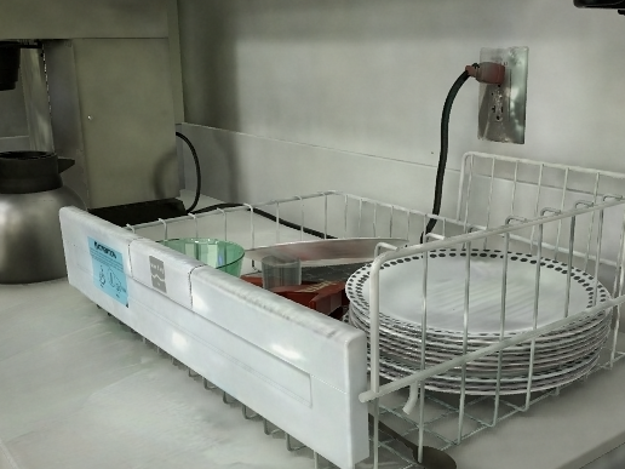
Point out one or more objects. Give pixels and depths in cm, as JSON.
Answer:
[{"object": "white wire dish rack", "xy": [280, 373], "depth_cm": 54.3}, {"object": "steel coffee carafe", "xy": [4, 221], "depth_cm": 100.5}]

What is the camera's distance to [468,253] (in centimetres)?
54.4

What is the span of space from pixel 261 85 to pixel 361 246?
1.876 ft

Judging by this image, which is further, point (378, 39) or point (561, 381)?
point (378, 39)

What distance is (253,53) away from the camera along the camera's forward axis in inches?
54.31

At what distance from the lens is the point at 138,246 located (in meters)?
0.72

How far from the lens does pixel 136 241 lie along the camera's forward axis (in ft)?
2.38

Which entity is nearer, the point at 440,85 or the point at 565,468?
the point at 565,468

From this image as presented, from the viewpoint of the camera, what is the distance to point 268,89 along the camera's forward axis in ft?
4.46

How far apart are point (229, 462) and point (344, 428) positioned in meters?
0.14

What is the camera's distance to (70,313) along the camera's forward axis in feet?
3.00

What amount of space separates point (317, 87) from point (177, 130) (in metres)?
0.52

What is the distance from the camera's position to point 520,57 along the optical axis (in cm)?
88.1

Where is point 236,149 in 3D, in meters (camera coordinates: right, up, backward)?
(-0.151, 0.169, -1.467)

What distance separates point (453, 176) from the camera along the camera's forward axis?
1.00 metres

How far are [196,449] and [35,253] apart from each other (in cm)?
52.7

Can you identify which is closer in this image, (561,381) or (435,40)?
(561,381)

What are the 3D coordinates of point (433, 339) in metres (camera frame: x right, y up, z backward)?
(0.109, -0.095, -0.659)
